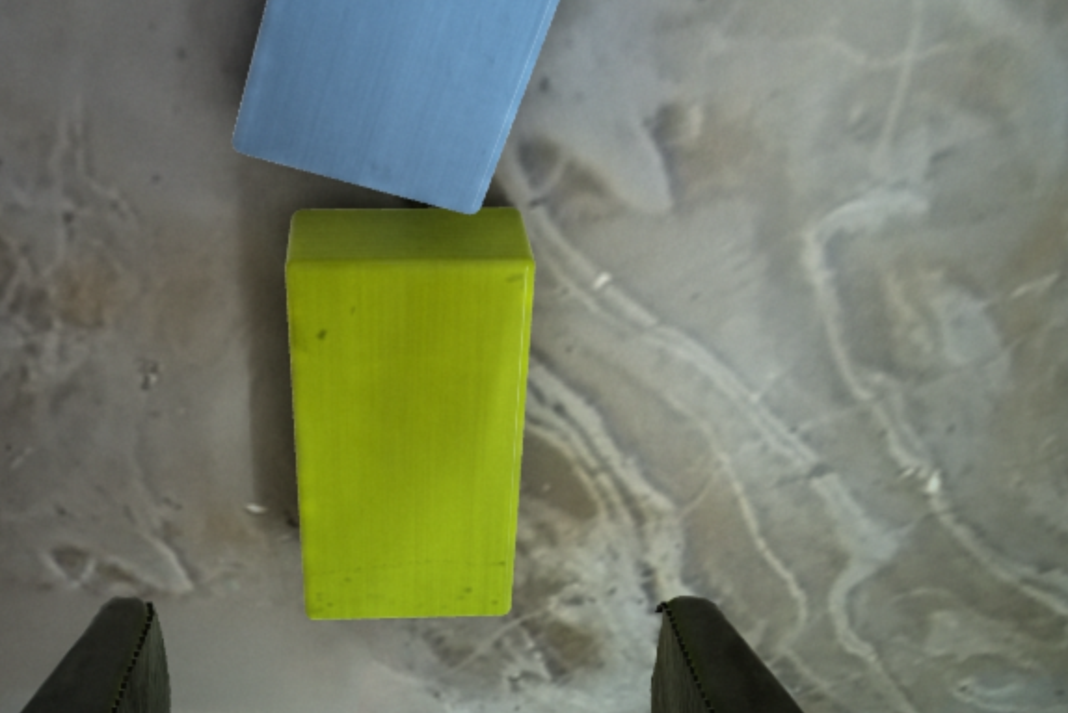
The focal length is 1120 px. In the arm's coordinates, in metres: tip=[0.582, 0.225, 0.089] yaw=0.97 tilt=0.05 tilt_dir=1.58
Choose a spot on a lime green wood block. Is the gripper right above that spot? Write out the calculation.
Lime green wood block: pixel (432, 324)
Spot straight below the gripper: (410, 441)
Error right in the picture ≈ 0.003 m
Error up in the picture ≈ 0.018 m
Picture right, in the arm's axes = (cos(yaw), sin(yaw)) = (cos(0.97), sin(0.97)) = (0.565, 0.825)
Picture up, in the arm's axes = (-sin(yaw), cos(yaw)) = (-0.825, 0.565)
Move = error right × picture right + error up × picture up = 0.003 × (0.565, 0.825) + 0.018 × (-0.825, 0.565) = (-0.013, 0.013) m
Target = tip + move = (0.582, 0.225) + (-0.013, 0.013) = (0.569, 0.238) m
Distance to move = √((-0.013)² + 0.013²) = 0.018 m
Lined up (within 0.02 m)? 0.018 < 0.02, so yes
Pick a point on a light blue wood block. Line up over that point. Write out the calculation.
Light blue wood block: pixel (391, 4)
Spot straight below the gripper: (410, 441)
Error right in the picture ≈ -0.002 m
Error up in the picture ≈ 0.057 m
Picture right, in the arm's axes = (cos(yaw), sin(yaw)) = (cos(0.97), sin(0.97)) = (0.565, 0.825)
Picture up, in the arm's axes = (-sin(yaw), cos(yaw)) = (-0.825, 0.565)
Move = error right × picture right + error up × picture up = -0.002 × (0.565, 0.825) + 0.057 × (-0.825, 0.565) = (-0.048, 0.031) m
Target = tip + move = (0.582, 0.225) + (-0.048, 0.031) = (0.534, 0.256) m
Distance to move = √((-0.048)² + 0.031²) = 0.057 m
Lined up before moving (within 0.02 m)? 0.057 ≥ 0.02, so no
